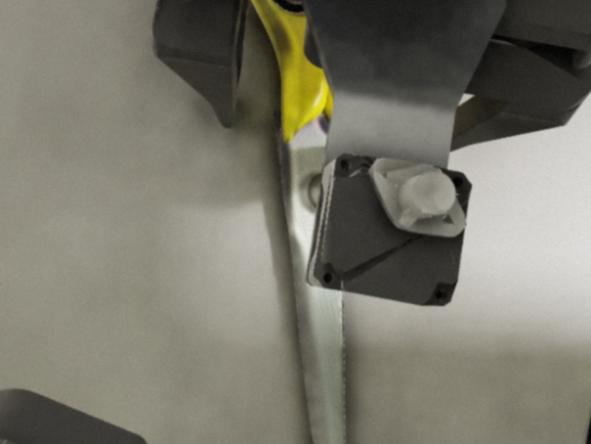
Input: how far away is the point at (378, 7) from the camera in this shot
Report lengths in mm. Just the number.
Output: 208
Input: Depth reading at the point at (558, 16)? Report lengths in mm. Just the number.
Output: 219
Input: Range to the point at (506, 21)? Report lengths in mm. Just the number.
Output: 217
